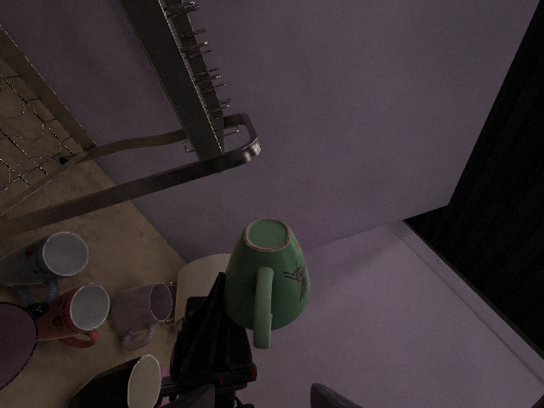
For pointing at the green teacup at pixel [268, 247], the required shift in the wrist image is up.
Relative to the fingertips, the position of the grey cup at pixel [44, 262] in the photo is higher.
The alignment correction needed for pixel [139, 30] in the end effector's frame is 10.8 centimeters to the left and 21.3 centimeters up.
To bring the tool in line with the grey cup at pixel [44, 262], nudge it left.
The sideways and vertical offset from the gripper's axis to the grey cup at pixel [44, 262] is 30.7 centimeters to the left and 3.0 centimeters down.
